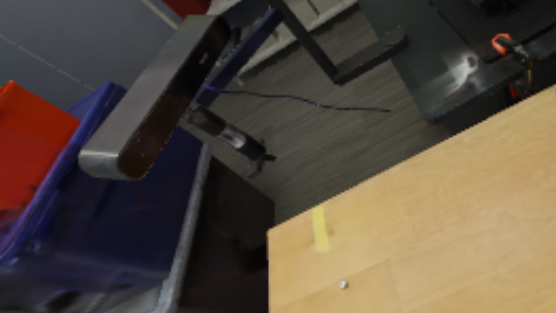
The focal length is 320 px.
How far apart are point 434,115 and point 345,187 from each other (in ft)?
3.50

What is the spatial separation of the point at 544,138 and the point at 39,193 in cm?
117.6

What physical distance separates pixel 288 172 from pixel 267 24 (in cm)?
132.5

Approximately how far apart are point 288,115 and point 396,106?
784mm

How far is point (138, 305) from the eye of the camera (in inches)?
49.26

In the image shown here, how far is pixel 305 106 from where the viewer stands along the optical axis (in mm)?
2064

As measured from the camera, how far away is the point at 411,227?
1.546ft

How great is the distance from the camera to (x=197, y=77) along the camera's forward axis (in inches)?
12.25

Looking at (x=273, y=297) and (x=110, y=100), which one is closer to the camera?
(x=273, y=297)

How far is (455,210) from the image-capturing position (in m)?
0.43

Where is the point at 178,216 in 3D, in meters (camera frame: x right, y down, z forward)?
(-0.299, 0.199, 1.290)

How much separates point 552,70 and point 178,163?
1442 millimetres

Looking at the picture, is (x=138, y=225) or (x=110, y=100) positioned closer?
(x=138, y=225)

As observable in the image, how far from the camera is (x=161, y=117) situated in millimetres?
284

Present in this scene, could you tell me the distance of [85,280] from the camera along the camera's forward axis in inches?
44.02

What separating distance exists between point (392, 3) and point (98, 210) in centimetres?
98.9

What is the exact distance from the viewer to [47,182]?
106.1 centimetres

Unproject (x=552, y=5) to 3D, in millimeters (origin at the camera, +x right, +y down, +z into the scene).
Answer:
(470, -260, 411)

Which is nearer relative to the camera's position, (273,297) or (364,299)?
(364,299)

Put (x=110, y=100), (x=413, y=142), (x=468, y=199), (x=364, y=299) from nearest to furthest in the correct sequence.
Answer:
1. (x=468, y=199)
2. (x=364, y=299)
3. (x=110, y=100)
4. (x=413, y=142)

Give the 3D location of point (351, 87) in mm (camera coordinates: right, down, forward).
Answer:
(474, -421, 1858)

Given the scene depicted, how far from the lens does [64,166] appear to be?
1091 mm

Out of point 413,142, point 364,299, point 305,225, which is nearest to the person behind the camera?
point 364,299
